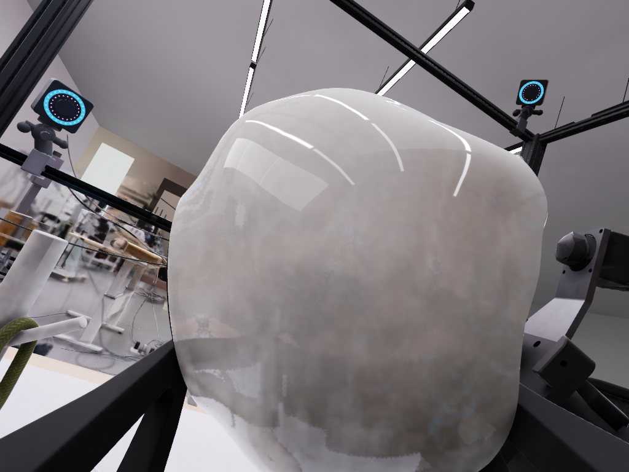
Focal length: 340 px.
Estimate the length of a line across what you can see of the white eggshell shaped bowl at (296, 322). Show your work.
Real size ≈ 8.2 cm
Edges: (167, 261), (528, 311)
Size in the image = √((528 − 167)² + (311 − 261)²) = 364 px
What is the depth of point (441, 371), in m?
0.059
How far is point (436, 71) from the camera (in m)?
1.653
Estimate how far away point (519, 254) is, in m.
0.067
